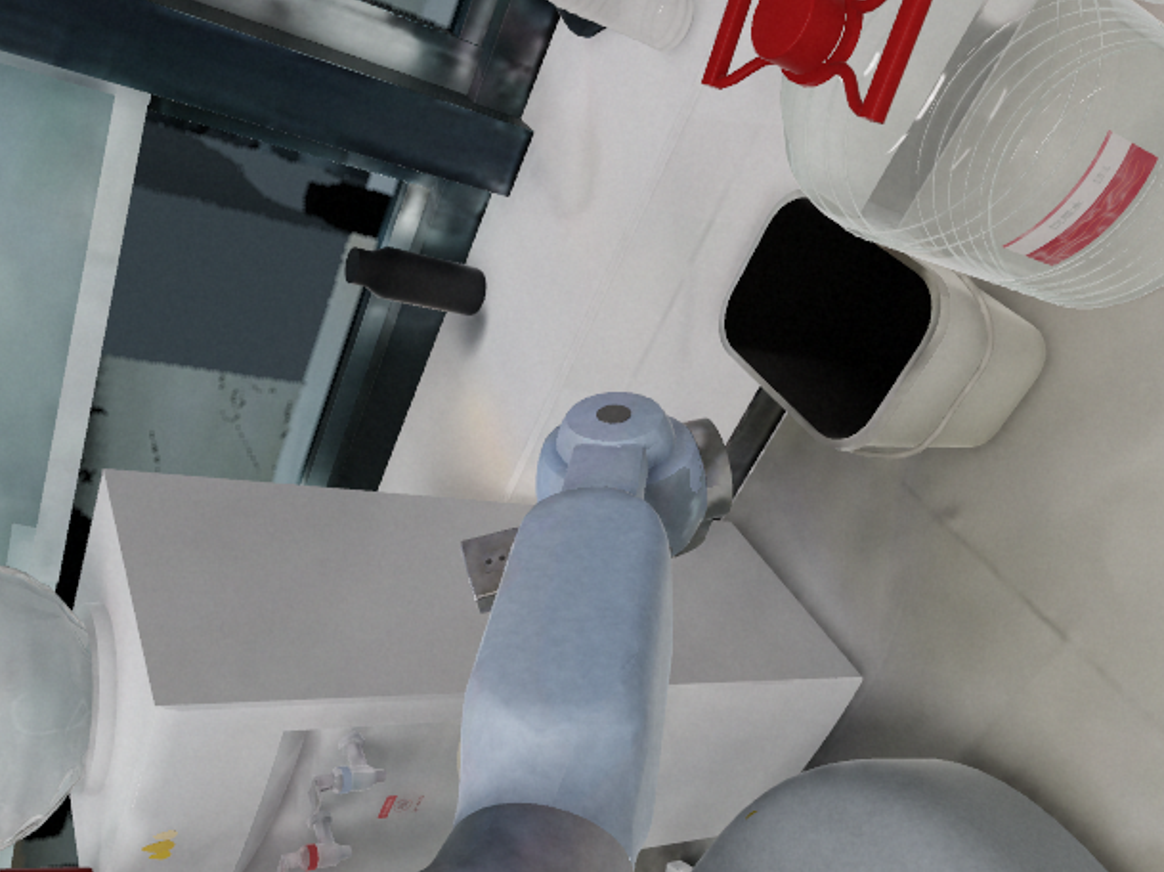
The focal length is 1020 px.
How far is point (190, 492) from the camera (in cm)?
99.0
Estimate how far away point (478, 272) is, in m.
1.315
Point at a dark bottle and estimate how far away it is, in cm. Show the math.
Location: (434, 274)
Edge pixels: (346, 264), (485, 292)
Span in pixels = √((485 − 346)² + (292 − 264)²) = 142 px
True span ≈ 17.8 cm
Distance = focal length × true span ÷ span in pixels = 1020 × 17.8 ÷ 142 = 127.9 cm
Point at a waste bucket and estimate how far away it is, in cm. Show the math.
Location: (809, 322)
Edge pixels: (734, 278), (1007, 416)
Span in pixels = √((1007 − 734)² + (416 − 278)²) = 306 px
True span ≈ 33.5 cm
Distance = focal length × true span ÷ span in pixels = 1020 × 33.5 ÷ 306 = 111.7 cm
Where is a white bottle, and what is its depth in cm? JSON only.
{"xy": [668, 6], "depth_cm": 98.4}
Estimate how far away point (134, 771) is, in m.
0.808
